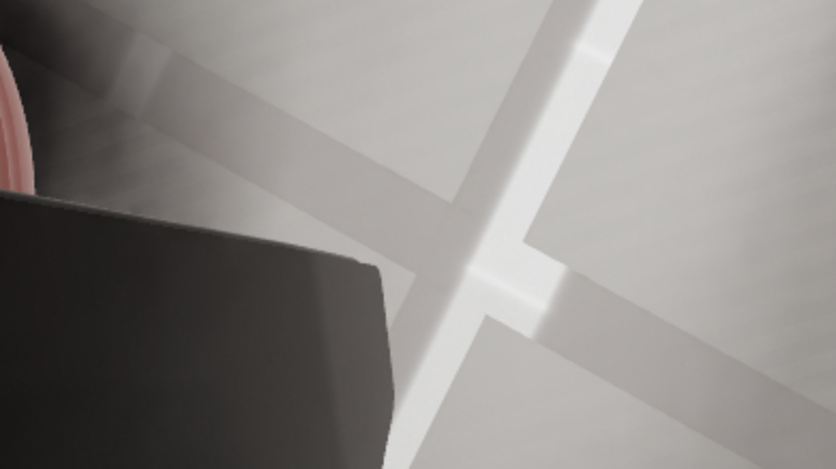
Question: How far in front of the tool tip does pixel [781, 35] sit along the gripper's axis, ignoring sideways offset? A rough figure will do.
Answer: Something like 10 centimetres.

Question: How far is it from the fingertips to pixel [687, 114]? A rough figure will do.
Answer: roughly 11 centimetres

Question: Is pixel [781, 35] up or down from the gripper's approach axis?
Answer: Move the gripper down.

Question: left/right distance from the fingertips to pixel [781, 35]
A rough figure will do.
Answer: Looks like 2 centimetres to the right.

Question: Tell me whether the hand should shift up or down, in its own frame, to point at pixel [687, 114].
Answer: It's down in the gripper's frame.

